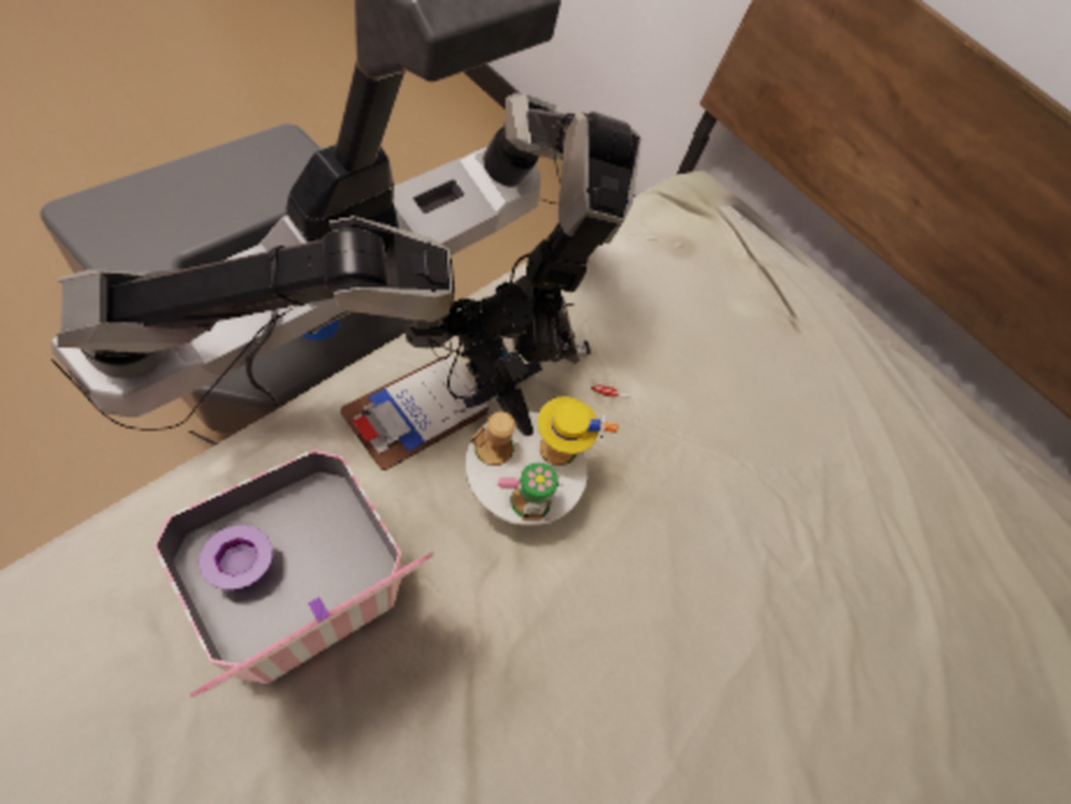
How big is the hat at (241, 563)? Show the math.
Actual size ≈ 7.5 cm
Endpoints: (213, 535), (257, 579)
Apparent size = √((257 - 213)² + (579 - 535)²) = 62 px
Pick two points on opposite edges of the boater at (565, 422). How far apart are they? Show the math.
Actual size ≈ 8.8 cm
Endpoints: (546, 403), (589, 447)
Apparent size = √((589 - 546)² + (447 - 403)²) = 62 px
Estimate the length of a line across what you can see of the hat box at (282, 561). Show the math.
Actual size ≈ 22.6 cm
Endpoints: (245, 481), (322, 648)
Apparent size = √((322 - 245)² + (648 - 481)²) = 184 px
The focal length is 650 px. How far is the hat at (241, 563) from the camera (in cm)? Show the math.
Distance from the camera = focal length · actual size / apparent size = 650 · 7.5 / 62 = 78.6 cm
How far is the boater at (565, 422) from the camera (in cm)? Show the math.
Distance from the camera = focal length · actual size / apparent size = 650 · 8.8 / 62 = 92.3 cm
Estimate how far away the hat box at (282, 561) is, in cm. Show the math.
Distance from the camera = focal length · actual size / apparent size = 650 · 22.6 / 184 = 79.8 cm
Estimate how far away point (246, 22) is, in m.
1.929
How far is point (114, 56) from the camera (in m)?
1.734
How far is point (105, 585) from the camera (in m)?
0.811
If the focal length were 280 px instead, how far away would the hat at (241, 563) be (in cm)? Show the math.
Distance from the camera = focal length · actual size / apparent size = 280 · 7.5 / 62 = 33.9 cm
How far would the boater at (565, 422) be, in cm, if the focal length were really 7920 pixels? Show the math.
Distance from the camera = focal length · actual size / apparent size = 7920 · 8.8 / 62 = 1124.1 cm
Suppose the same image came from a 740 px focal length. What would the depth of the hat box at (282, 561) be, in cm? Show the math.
Distance from the camera = focal length · actual size / apparent size = 740 · 22.6 / 184 = 90.9 cm
